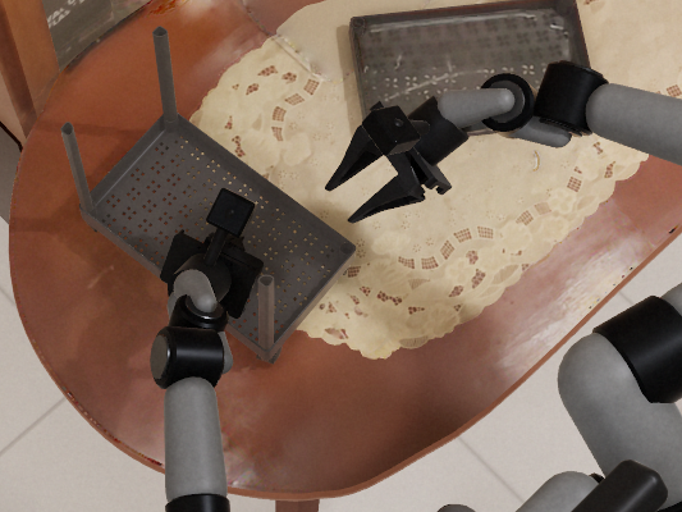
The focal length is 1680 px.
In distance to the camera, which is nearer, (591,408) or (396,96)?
(591,408)

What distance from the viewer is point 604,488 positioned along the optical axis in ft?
4.152

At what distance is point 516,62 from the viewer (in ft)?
6.850

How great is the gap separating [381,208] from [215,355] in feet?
0.737

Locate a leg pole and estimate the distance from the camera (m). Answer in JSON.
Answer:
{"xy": [265, 334], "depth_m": 1.828}

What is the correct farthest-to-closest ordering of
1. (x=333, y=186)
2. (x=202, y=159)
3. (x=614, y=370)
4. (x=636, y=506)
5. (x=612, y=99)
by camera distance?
(x=202, y=159), (x=333, y=186), (x=612, y=99), (x=614, y=370), (x=636, y=506)

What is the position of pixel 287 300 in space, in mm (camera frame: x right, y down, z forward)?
(-62, 51, 1928)

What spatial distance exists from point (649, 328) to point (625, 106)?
277 mm

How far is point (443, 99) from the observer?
5.423 feet

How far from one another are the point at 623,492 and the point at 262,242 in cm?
78.5

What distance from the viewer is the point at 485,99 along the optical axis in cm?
162.7

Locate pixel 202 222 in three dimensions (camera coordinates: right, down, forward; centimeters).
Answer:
(-16.1, -3.9, 195.9)

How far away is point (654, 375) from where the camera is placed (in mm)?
1384

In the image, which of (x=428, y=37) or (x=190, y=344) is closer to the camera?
(x=190, y=344)

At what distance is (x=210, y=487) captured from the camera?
1644mm

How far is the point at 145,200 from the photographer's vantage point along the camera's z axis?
6.449ft

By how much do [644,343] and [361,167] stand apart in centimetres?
43.4

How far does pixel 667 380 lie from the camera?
1388 millimetres
